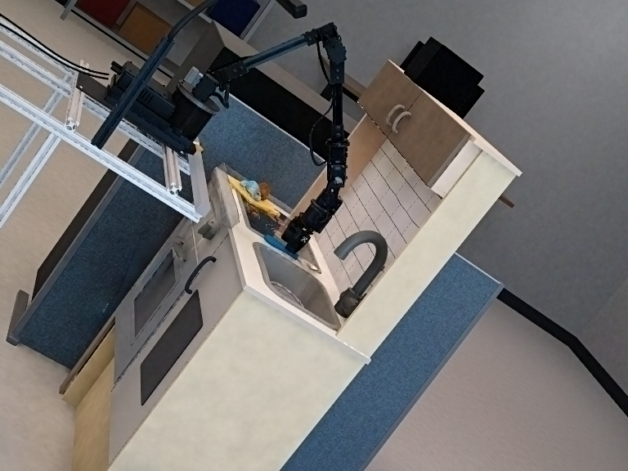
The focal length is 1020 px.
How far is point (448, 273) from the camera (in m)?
2.75
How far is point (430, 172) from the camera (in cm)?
178.8
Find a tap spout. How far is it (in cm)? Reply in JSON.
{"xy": [380, 259], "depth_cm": 195.5}
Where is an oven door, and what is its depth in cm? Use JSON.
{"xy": [135, 332], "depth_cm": 220.5}
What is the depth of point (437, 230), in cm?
179.7
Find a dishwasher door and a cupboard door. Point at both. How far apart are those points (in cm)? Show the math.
Dishwasher door: at (132, 405), depth ≈ 195.2 cm
Cupboard door: at (378, 96), depth ≈ 221.3 cm
Gap across the image ≈ 79.1 cm
Depth gap = 221.3 − 195.2 = 26.1 cm
Straight-line distance = √(gap across the image² + depth gap²) = √(79.1² + 26.1²) = 83.3 cm
